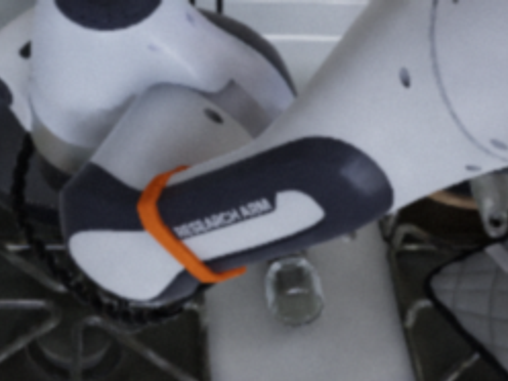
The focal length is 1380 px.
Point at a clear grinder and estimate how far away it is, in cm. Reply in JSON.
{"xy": [287, 283], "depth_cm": 116.3}
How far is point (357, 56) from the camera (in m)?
0.670
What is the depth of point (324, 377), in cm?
115.6
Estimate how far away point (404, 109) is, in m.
0.656
